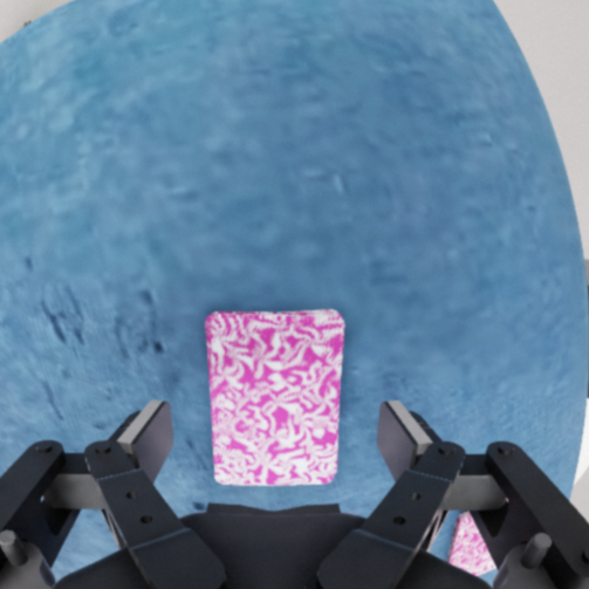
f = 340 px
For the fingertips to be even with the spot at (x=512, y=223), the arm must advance 1.7 cm.
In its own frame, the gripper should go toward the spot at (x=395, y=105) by 5.6 cm to the right and 13.9 cm up.
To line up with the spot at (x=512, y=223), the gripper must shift right.
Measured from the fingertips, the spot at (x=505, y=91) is 20.5 cm away.
